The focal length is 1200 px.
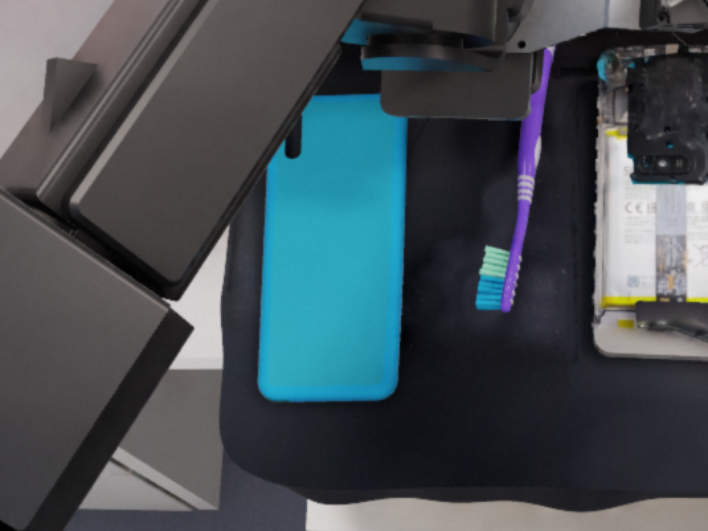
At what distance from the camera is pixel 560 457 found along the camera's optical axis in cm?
54.4

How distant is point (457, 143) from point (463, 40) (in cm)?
16.2

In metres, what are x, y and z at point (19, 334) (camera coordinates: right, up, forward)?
(-0.093, -0.019, 0.329)

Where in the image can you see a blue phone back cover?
(350, 151)

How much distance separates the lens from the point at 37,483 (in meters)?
0.328

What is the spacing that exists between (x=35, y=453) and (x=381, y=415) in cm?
25.7

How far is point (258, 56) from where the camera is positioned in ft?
1.195

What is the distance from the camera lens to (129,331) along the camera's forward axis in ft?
1.117

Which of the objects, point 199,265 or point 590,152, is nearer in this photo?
point 199,265

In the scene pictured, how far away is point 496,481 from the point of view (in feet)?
1.785

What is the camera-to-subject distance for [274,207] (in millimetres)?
605

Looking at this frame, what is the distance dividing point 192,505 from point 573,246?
97.5cm

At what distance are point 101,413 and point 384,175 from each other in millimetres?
286

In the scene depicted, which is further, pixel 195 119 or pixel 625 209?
pixel 625 209

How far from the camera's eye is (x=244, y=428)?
57.3 centimetres

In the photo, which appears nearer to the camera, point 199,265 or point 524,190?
point 199,265

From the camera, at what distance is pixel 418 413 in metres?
0.561

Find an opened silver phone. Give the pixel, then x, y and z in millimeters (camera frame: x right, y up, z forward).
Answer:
(696, 229), at (159, 17, 563)

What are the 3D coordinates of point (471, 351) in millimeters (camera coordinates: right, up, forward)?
(55, -41, 568)
